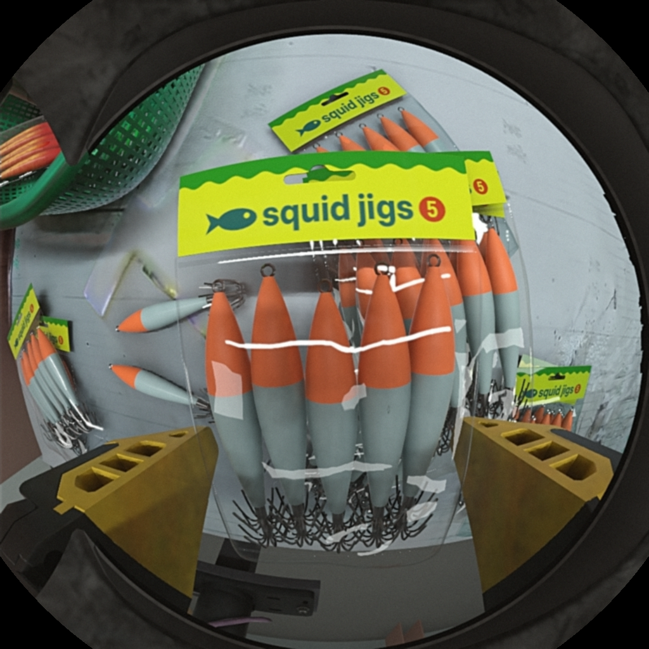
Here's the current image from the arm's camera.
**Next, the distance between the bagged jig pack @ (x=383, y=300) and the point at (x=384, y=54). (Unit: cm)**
22.0

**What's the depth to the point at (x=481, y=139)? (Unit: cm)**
14.9

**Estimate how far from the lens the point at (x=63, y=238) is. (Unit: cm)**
16.3

